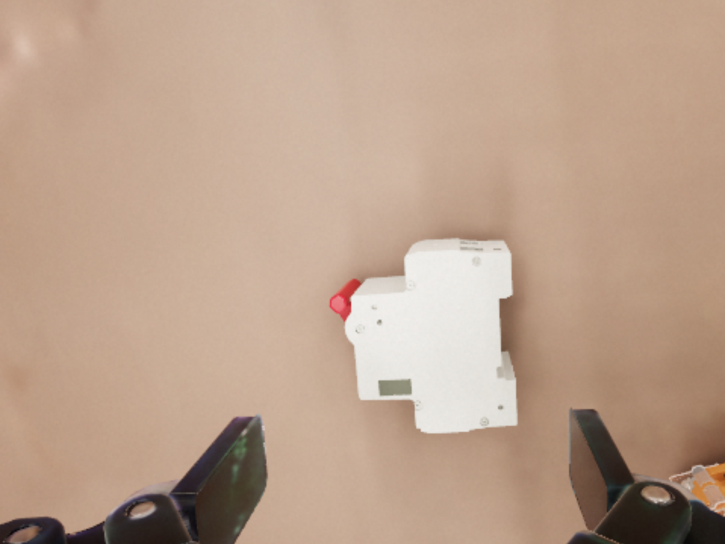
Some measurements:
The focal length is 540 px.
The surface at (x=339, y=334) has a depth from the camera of 0.260 m.
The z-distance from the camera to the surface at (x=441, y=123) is 0.233 m.
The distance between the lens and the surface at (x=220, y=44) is 0.245 m.
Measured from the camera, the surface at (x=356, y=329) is 0.222 m away.
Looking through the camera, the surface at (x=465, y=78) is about 0.227 m away.
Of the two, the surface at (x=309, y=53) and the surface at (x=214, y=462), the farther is the surface at (x=309, y=53).
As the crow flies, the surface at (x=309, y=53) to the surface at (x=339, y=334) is 0.127 m.
